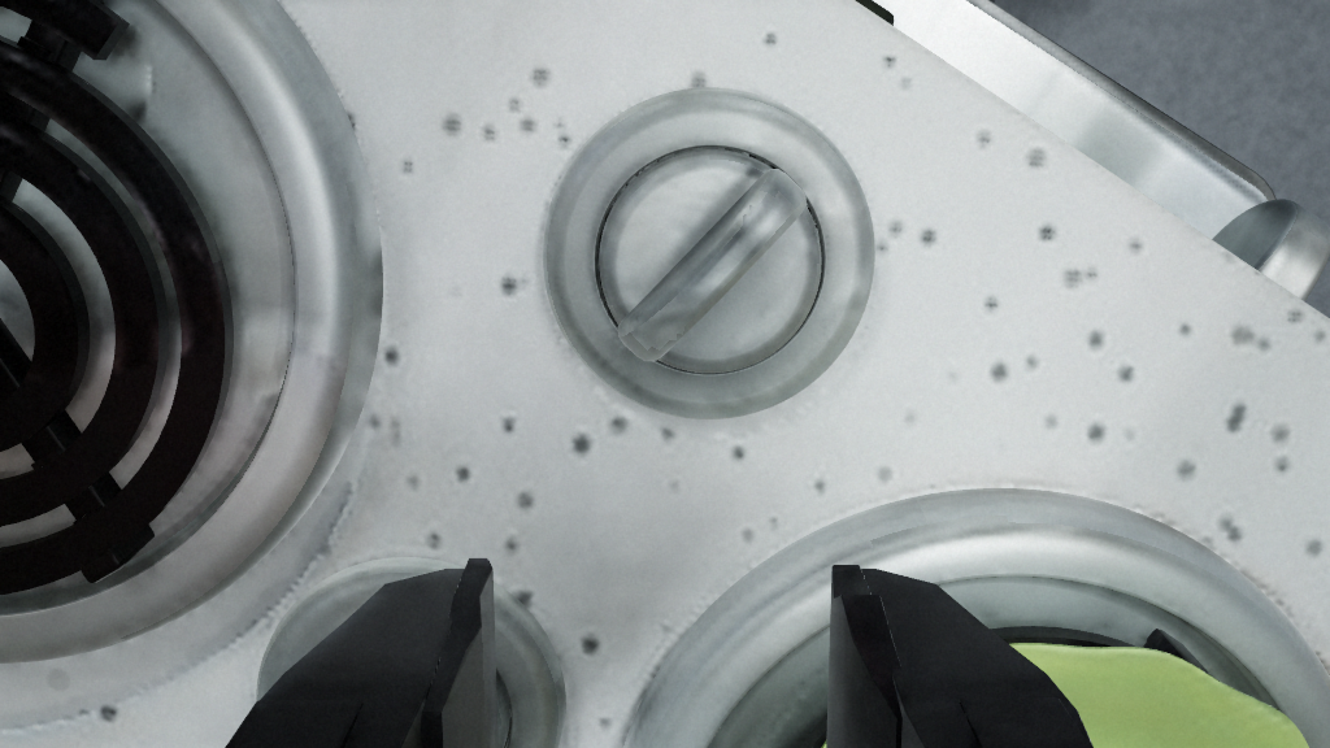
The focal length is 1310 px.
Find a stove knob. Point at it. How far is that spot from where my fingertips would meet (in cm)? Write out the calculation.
Where the fingertips would meet: at (659, 654), depth ≈ 15.8 cm
Stove knob: at (748, 272), depth ≈ 20.7 cm
Ahead = object depth − fingertip depth = 20.7 − 15.8 = 4.9 cm
Right of the fingertips ≈ 1.4 cm
Down from the fingertips ≈ -5.0 cm
Straight-line distance = √(ahead² + right² + down²) = √(4.9² + 1.4² + (-5.0)²) = 7.1 cm
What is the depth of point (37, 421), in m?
0.21
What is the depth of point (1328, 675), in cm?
22.5
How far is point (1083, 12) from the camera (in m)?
0.73
